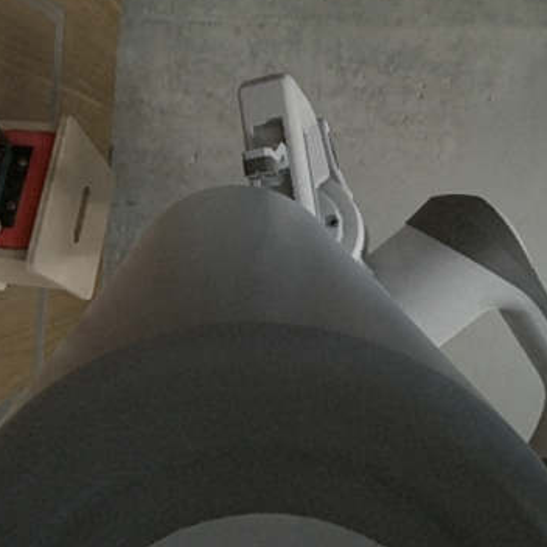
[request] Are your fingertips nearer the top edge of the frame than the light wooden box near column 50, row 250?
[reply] no
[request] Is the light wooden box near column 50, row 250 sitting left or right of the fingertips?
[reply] left
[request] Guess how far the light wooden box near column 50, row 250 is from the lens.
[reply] about 505 millimeters
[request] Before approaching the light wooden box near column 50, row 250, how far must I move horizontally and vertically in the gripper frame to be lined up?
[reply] 159 millimeters to the left and 25 millimeters down
